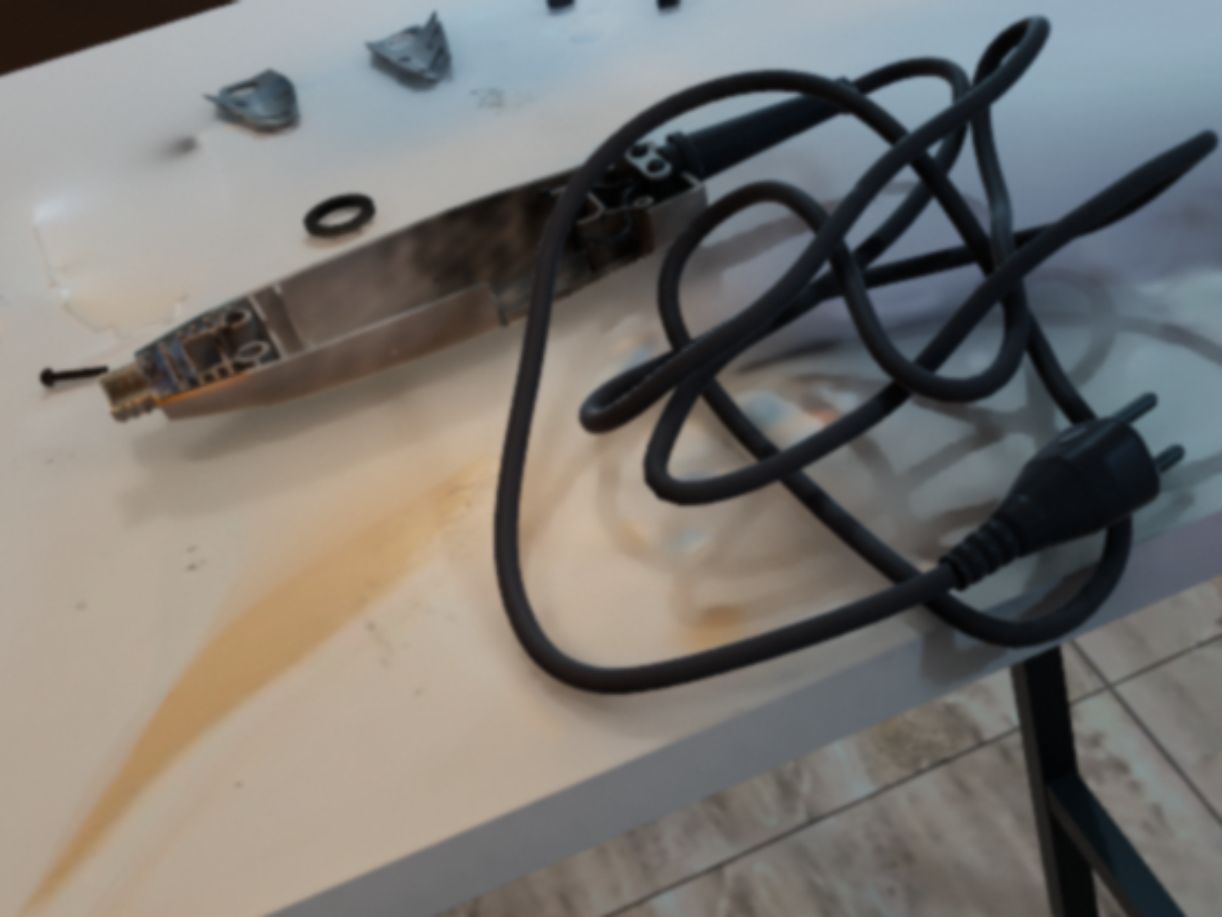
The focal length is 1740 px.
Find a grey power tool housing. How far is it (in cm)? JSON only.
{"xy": [272, 333], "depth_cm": 44.5}
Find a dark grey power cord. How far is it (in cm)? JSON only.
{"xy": [1079, 488], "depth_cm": 34.4}
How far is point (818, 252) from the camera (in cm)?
38.3
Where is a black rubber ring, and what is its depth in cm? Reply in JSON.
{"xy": [344, 228], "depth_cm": 53.5}
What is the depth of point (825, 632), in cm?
33.7
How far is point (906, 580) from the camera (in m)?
0.339
